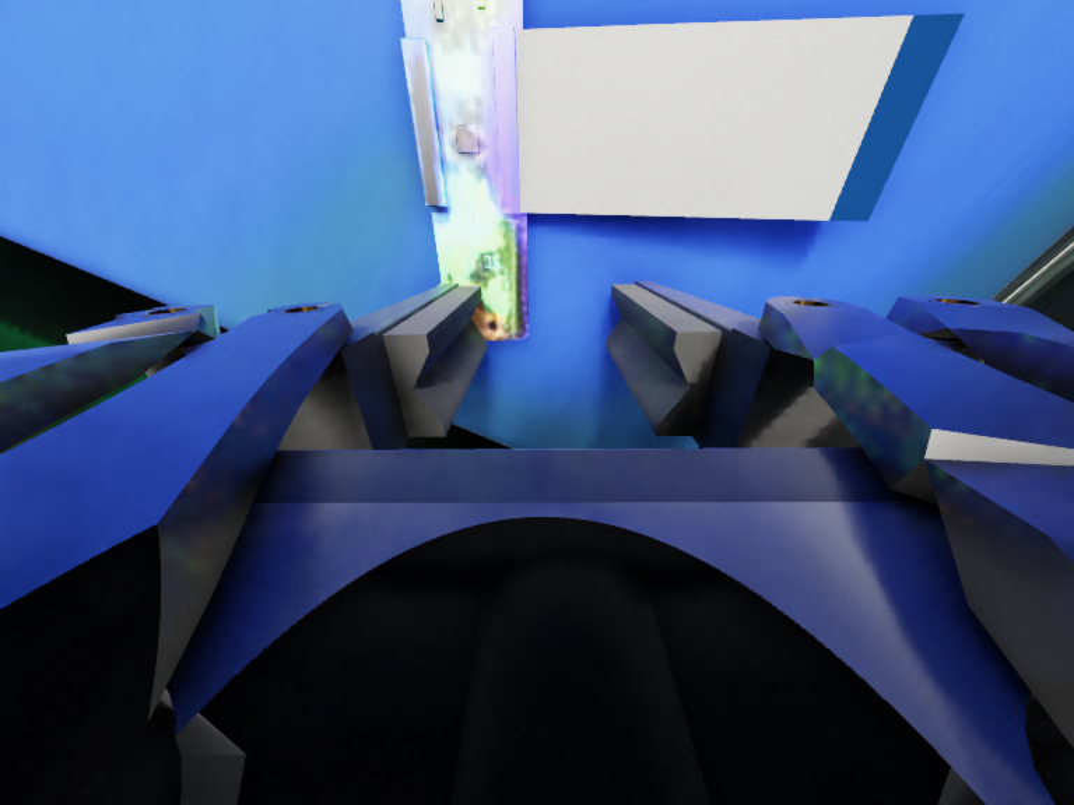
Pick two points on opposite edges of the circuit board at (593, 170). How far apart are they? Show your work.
True span ≈ 12.1 cm
Opposite edges: (421, 170), (891, 170)
Span in the image = 891 − 421 = 470 px
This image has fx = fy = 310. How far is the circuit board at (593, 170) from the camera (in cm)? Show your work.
Depth = focal length × true span / span in the image = 310 × 12.1 / 470 = 8.0 cm
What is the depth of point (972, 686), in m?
0.010
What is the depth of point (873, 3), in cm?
7.7
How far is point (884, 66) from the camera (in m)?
0.070
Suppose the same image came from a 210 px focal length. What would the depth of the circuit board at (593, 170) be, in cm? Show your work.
Depth = focal length × true span / span in the image = 210 × 12.1 / 470 = 5.4 cm
